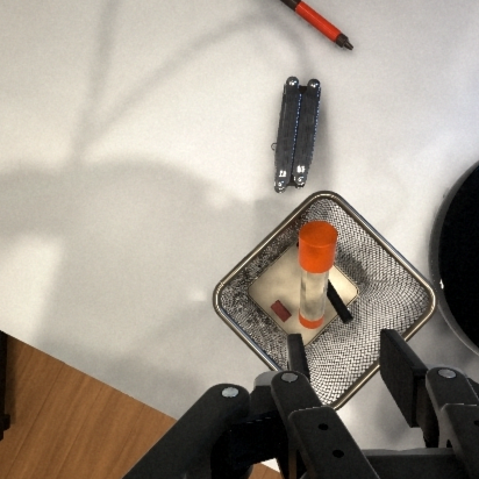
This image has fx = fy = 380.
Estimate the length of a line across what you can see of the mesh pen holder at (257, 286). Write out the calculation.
True size ~ 9.8 cm
Opposite edges: (262, 362), (385, 238)
Size in pixels = sqrt((385 - 262)**2 + (362 - 238)**2) = 175 px
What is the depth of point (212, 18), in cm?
34.1
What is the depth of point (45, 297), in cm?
32.9
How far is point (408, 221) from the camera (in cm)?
32.4
